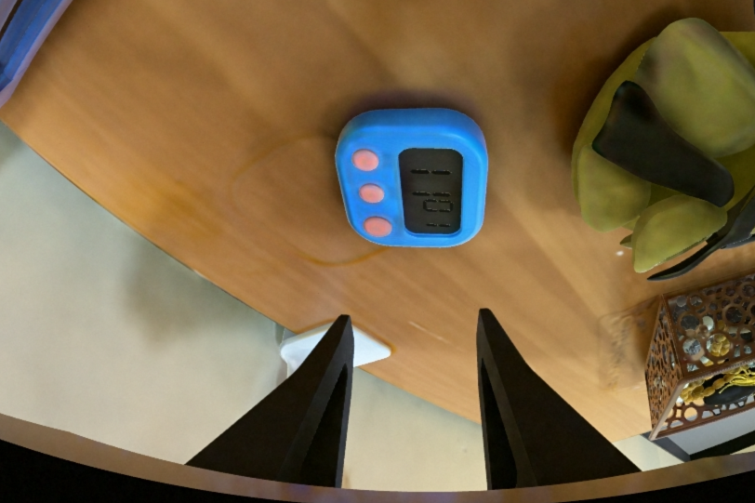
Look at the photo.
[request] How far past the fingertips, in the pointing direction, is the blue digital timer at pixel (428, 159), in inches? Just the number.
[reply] 2.4
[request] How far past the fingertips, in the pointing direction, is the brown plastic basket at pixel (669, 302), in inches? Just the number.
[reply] 4.0
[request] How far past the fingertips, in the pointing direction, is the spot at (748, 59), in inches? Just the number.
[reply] 1.2
